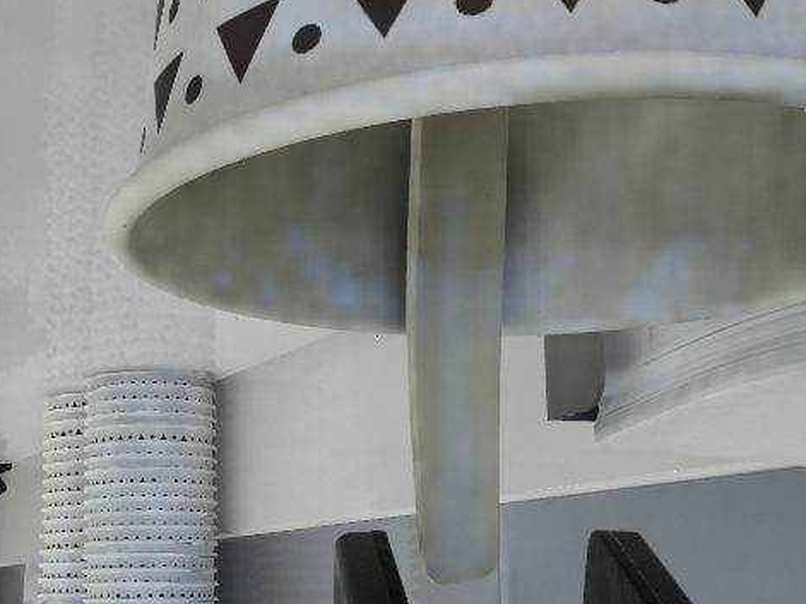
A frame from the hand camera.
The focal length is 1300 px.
**How far is point column 699, row 252 beyond where the jaws currently end, along the gripper axis? In cm, please.**
Counting only the direction the gripper points, point column 699, row 252 is ahead of the jaw tips by 0.9 cm.

**Estimate the vertical offset, in the gripper's own frame, from the end-effector axis to the cream spoon. In cm, please.**
In the end effector frame, the vertical misalignment between the approach axis and the cream spoon is 3.2 cm up.

**What side-to-side motion aligns the claw with point column 699, row 252? In cm, please.**
The left-right offset of point column 699, row 252 with respect to the end effector is 2.7 cm right.

**Could you work out the full three-part move from my fingertips to point column 444, row 582? In cm, please.**
The three-part move needed to put the fingertips on point column 444, row 582 is 0.4 cm left, 0.0 cm up and 0.5 cm forward.

**Where does point column 112, row 106 sit, left or right, with respect to the gripper?**
To line up with point column 112, row 106, the gripper must shift left.

